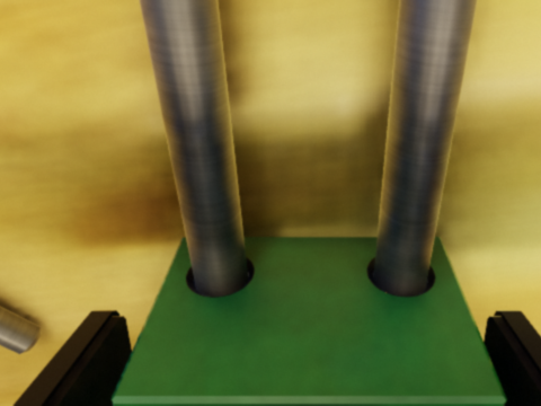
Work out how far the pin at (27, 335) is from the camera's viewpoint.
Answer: Approx. 14.3 cm.
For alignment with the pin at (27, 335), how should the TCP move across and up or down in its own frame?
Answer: Left: 9.3 cm, then down: 1.5 cm.
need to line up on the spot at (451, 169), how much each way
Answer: Right: 3.9 cm, then up: 4.3 cm.
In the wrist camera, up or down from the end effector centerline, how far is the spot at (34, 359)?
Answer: Down: 3.5 cm.
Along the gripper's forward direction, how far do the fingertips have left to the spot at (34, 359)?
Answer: Approx. 2.7 cm.
